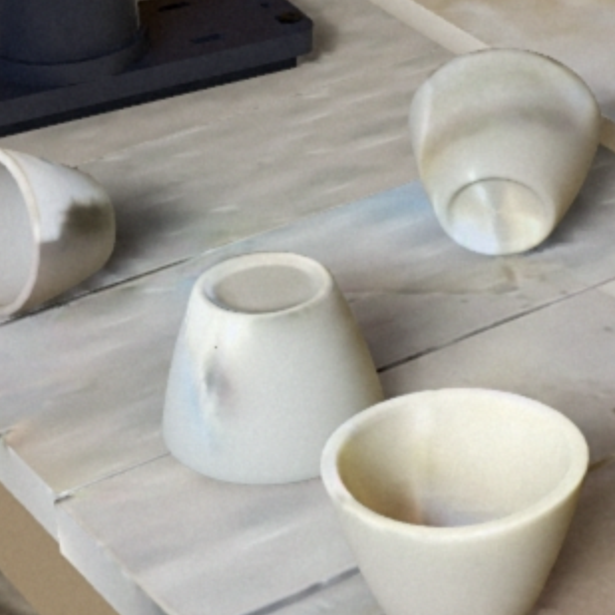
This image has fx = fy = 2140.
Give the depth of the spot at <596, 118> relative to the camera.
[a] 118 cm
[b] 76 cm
b
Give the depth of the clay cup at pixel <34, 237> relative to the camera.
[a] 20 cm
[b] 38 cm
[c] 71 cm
c
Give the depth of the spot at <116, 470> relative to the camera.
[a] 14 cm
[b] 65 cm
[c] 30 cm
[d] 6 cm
b
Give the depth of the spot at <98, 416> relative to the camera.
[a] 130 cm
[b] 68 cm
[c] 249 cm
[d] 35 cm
b
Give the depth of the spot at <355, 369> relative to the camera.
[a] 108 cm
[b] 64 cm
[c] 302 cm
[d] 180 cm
b
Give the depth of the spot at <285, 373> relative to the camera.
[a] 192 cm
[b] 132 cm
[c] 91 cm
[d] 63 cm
d
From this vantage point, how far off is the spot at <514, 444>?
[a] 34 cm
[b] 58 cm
b
